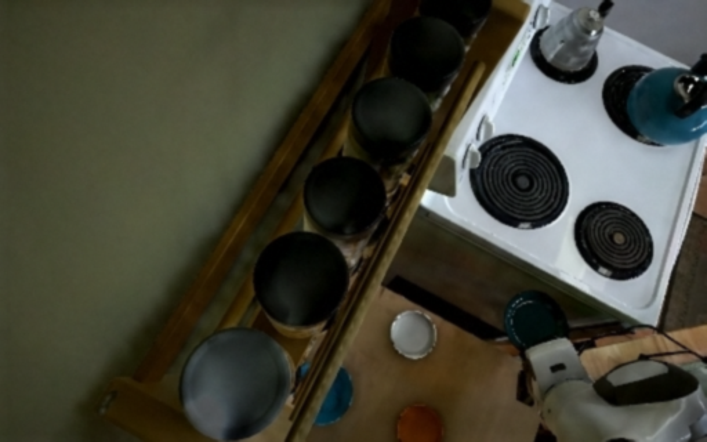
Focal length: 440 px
distance camera the spice jar at [220, 394]
approx. 17.1 cm
Between the surface at [562, 419] and the silver gooseneck kettle at [570, 50], which is at greater depth?
the silver gooseneck kettle at [570, 50]
Could you tell me how far apart the surface at [562, 419] and the silver gooseneck kettle at [570, 50] really are?
approx. 92.4 cm
Length of the straight line joining the spice jar at [220, 394] and the surface at [348, 343]?
approx. 9.7 cm
Which has more distance from the camera: the surface at [657, 431] or the surface at [453, 120]?
the surface at [657, 431]
Check the photo: how much farther is the surface at [678, 145] than the surface at [348, 343]?
approx. 88.4 cm
Determine the additional camera distance of the surface at [398, 300] over the surface at [307, 399].
approx. 68.8 cm
